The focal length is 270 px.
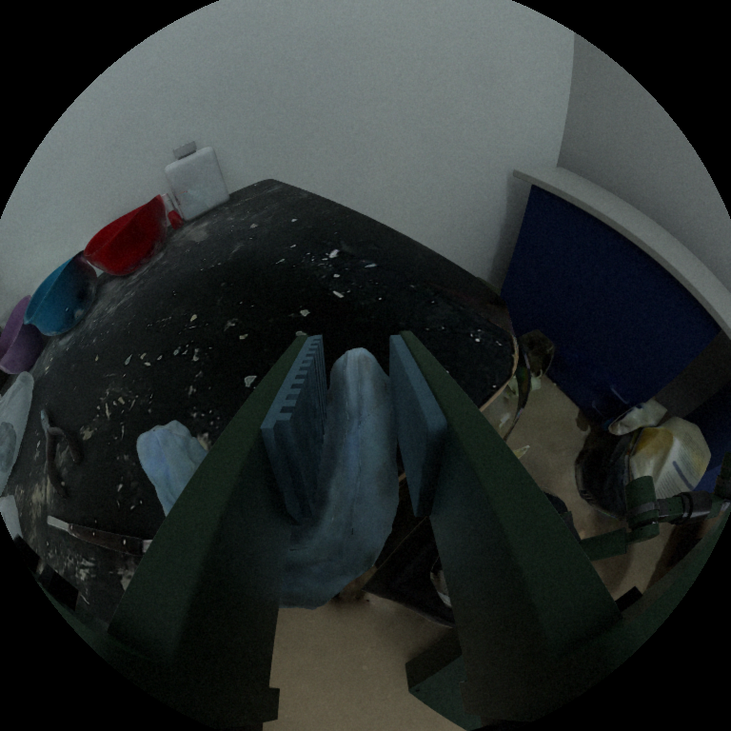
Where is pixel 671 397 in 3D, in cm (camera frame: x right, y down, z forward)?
(183.0, 19.1, 86.0)

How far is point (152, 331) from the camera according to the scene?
176 mm

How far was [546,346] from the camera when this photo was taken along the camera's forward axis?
862 millimetres

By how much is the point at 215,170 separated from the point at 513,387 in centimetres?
98.9

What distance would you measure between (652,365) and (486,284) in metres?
1.06

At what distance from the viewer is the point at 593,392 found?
930 mm

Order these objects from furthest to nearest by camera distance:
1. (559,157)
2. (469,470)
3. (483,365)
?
(559,157), (483,365), (469,470)

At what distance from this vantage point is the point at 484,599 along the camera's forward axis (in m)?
0.02

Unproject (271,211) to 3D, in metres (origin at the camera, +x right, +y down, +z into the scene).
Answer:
(-0.113, -0.185, 0.277)

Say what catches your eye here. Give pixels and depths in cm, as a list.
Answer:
- red bowl (134, 234): 20.4 cm
- white container (201, 194): 29.2 cm
- pliers (76, 453): 10.9 cm
- blue bowl (79, 278): 18.5 cm
- knife (125, 545): 7.7 cm

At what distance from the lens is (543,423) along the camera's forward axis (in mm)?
1019

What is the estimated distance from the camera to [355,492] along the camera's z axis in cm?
6.0

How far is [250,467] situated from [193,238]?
14.12 inches

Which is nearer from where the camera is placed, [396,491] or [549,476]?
[396,491]

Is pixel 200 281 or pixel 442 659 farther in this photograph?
pixel 442 659

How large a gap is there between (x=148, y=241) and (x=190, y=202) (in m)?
0.11

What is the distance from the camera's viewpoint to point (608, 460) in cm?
71.3

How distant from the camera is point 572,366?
98.6cm
